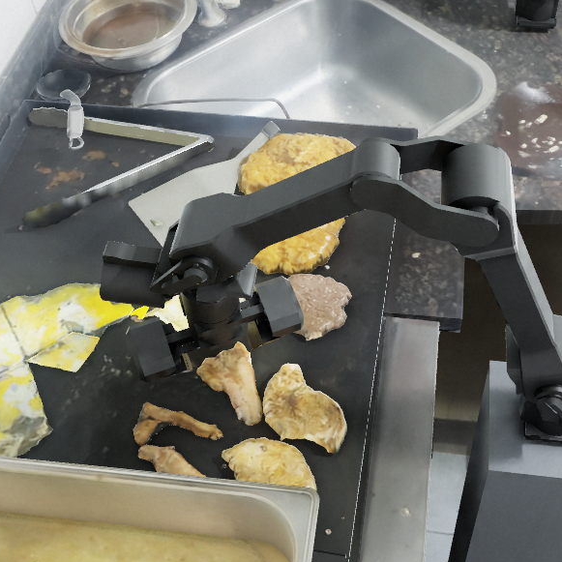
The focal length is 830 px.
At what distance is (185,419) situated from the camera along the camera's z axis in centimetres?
95.6

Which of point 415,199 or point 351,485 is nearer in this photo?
point 415,199

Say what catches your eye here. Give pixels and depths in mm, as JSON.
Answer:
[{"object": "white tap", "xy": [217, 14], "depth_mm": 1457}]

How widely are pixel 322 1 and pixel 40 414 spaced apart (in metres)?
0.924

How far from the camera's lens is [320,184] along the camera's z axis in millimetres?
671

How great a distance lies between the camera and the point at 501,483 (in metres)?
0.915

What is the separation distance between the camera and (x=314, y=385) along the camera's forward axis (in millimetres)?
975

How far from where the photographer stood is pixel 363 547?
86.2 centimetres

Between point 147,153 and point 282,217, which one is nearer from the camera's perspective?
point 282,217

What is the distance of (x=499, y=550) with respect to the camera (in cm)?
106.8

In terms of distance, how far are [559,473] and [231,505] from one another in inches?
14.51

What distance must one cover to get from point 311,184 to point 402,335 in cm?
39.2

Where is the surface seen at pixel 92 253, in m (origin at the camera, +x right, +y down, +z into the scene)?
(-0.255, -0.037, 1.130)

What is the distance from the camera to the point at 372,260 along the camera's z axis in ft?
3.553

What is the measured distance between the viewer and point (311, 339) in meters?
1.013

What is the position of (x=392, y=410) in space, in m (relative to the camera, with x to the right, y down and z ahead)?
(0.129, 0.150, 0.957)

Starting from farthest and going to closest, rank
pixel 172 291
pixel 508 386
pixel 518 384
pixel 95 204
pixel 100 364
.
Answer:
1. pixel 95 204
2. pixel 100 364
3. pixel 508 386
4. pixel 518 384
5. pixel 172 291

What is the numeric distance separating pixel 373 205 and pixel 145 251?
0.818 feet
